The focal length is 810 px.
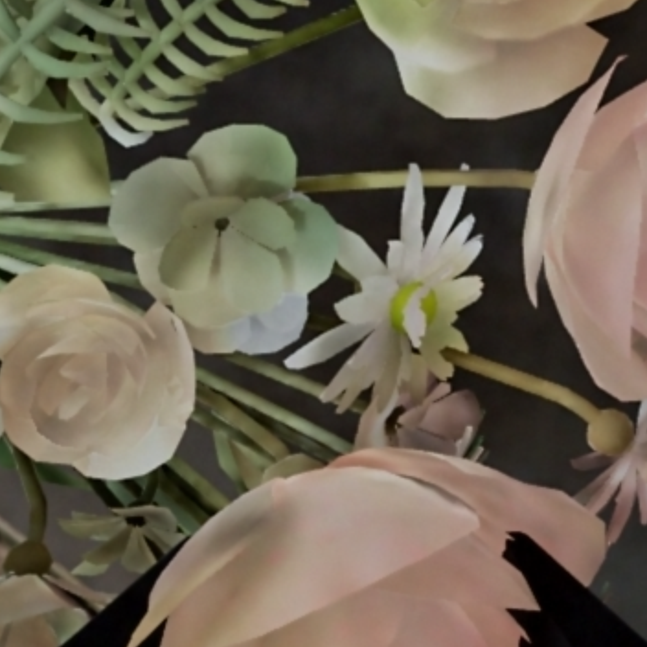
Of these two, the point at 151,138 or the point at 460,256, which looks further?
the point at 151,138

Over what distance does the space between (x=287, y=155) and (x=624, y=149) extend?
1.57 inches

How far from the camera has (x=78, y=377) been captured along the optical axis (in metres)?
0.101

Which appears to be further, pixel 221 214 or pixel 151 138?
pixel 151 138

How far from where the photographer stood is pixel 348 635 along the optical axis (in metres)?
0.082

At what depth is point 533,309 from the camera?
0.164 metres

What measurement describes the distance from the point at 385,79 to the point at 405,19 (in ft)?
0.207

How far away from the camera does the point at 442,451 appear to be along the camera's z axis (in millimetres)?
141

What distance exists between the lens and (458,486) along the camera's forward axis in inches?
4.26

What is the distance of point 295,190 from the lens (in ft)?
0.394

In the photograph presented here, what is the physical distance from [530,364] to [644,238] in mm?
101

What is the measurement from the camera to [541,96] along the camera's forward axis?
85mm

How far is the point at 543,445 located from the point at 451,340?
8.1 centimetres

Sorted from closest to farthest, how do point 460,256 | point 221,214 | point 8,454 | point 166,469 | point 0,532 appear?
point 221,214 → point 460,256 → point 8,454 → point 166,469 → point 0,532

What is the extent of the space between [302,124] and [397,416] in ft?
0.214

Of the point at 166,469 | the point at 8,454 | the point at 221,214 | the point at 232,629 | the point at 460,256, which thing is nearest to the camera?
the point at 232,629

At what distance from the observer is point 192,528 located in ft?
0.671

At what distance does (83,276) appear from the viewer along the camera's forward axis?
108 mm

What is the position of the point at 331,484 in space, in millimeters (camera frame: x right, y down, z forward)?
(1, 18, 92)

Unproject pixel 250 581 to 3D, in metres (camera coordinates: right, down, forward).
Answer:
(-0.007, 0.025, 0.082)

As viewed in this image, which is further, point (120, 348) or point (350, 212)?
point (350, 212)

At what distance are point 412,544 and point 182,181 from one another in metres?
0.049

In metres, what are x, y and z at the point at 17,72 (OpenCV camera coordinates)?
(-0.038, -0.031, 0.100)
